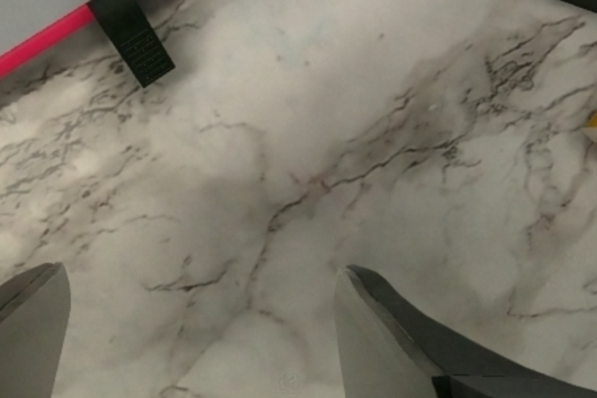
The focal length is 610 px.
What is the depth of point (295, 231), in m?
0.223
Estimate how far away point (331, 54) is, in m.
0.215
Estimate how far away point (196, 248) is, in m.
0.220
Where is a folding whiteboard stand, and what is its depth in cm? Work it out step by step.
Pixel: (123, 5)
Endpoints: (114, 46), (149, 22)
Apparent size = √((149 − 114)² + (46 − 22)²) = 42 px
Actual size ≈ 1.2 cm
Distance from the camera = focal length × actual size ÷ apparent size = 610 × 1.2 ÷ 42 = 17.4 cm
